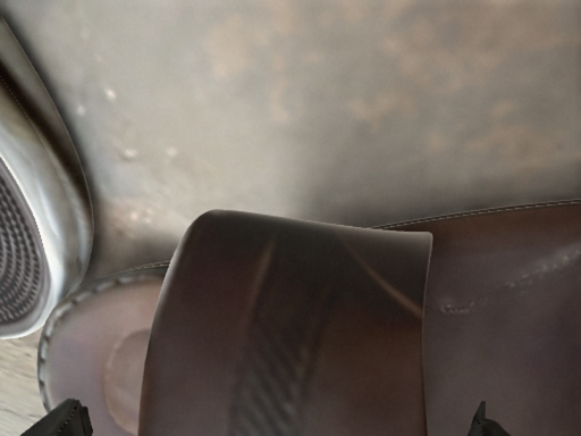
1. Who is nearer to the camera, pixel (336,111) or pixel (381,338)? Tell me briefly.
Between pixel (336,111) and pixel (381,338), the one closer to the camera is pixel (381,338).
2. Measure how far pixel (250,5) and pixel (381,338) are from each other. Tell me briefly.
Measured in 3D, the distance from pixel (250,5) to pixel (381,338) is 86 millimetres.
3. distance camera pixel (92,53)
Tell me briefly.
Pixel (92,53) has a depth from the camera of 132 millimetres.
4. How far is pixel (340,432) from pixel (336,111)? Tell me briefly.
Taking depth into account, pixel (340,432) and pixel (336,111) are 85 millimetres apart.
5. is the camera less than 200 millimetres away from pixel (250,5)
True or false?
True
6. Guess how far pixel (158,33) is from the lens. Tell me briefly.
Seen from the camera, pixel (158,33) lies at a depth of 124 millimetres.
